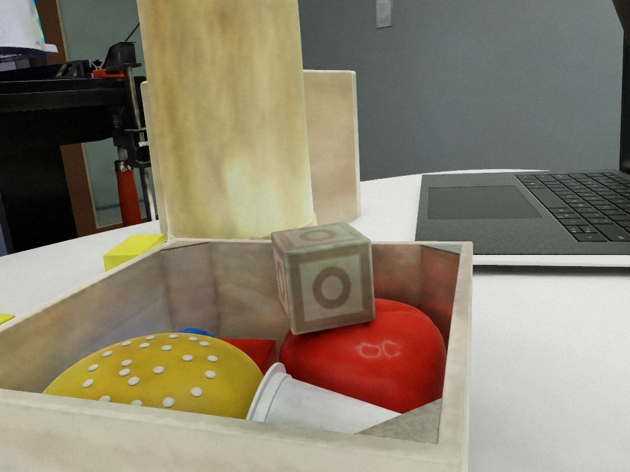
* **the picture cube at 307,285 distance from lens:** 0.170 m.
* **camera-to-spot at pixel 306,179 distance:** 0.314 m.
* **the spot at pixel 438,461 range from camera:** 0.086 m.
